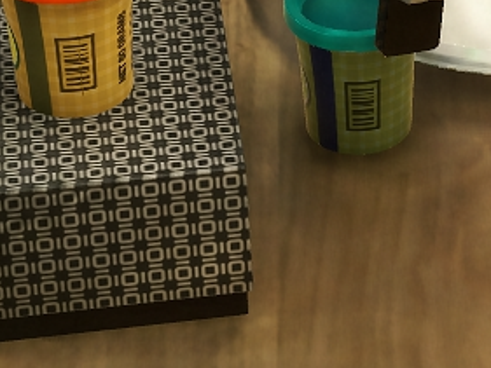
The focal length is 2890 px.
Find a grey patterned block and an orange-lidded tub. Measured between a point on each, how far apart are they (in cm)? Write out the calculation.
Grey patterned block: at (144, 311), depth: about 94.7 cm
Orange-lidded tub: at (70, 37), depth: about 92.8 cm
Gap across the image: about 9.3 cm
Depth gap = 94.7 - 92.8 = 1.9 cm
Total distance = sqrt(gap across the image^2 + depth gap^2) = sqrt(9.3^2 + 1.9^2) = 9.5 cm
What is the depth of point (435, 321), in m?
0.952
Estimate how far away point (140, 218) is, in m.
0.926
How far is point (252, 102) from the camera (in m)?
1.064
